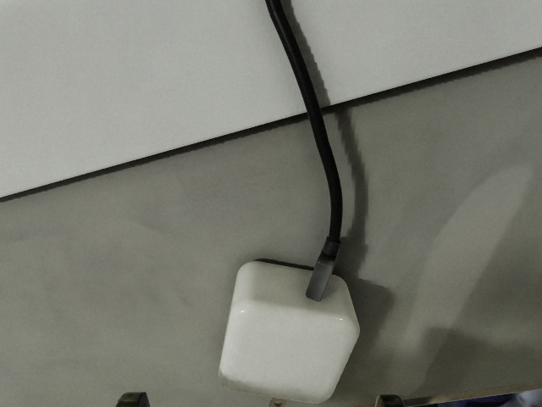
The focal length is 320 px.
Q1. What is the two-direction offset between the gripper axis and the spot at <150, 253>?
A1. 45 mm to the left / 35 mm up

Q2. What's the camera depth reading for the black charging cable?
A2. 92 mm

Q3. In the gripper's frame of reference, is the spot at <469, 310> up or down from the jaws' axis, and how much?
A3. 6 mm up

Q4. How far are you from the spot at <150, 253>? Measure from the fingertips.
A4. 65 mm

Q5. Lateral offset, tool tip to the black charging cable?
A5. 18 mm to the right

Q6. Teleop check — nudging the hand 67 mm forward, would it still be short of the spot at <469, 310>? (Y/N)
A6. N

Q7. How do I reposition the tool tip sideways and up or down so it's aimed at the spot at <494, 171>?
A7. 81 mm to the right / 70 mm up

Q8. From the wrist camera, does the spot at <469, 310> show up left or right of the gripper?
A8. Right

